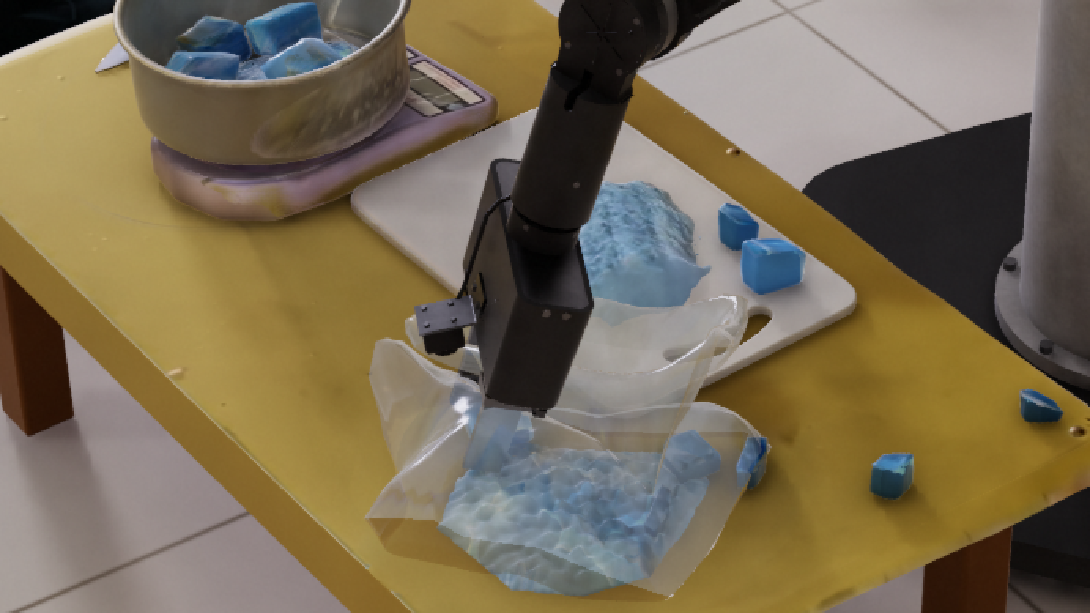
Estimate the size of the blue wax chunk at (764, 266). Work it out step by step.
True size ≈ 4.1 cm
Opposite edges: (740, 266), (804, 266)
Apparent size = 804 − 740 = 64 px
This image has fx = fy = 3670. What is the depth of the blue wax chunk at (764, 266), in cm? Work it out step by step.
Distance = focal length × true size / apparent size = 3670 × 4.1 / 64 = 235.1 cm
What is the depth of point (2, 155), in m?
2.48
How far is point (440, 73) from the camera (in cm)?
250.3
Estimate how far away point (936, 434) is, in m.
2.22
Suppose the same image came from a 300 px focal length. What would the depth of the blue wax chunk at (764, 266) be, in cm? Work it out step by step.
Distance = focal length × true size / apparent size = 300 × 4.1 / 64 = 19.2 cm
